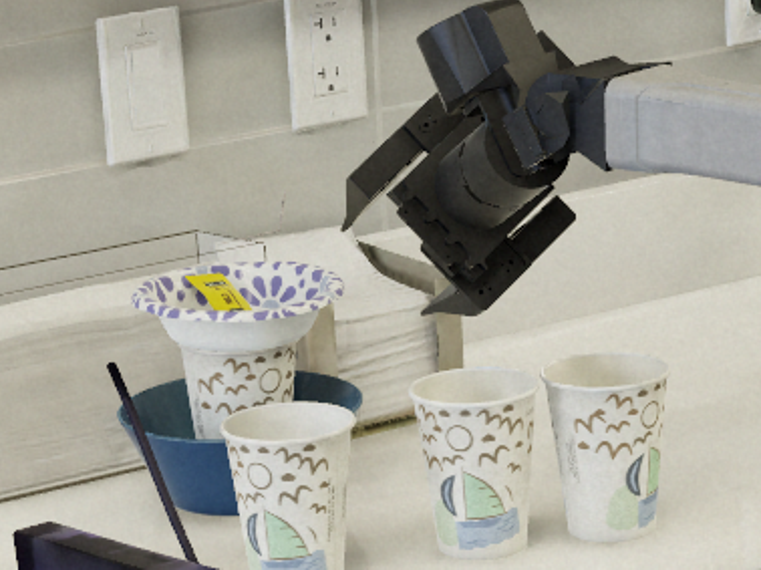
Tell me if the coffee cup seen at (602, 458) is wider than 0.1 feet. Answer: Yes
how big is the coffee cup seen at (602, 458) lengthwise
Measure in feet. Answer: Roughly 0.4 feet.
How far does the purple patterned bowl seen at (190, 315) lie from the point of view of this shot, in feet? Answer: Approximately 7.7 feet.
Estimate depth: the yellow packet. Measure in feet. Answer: It's about 8.0 feet away.
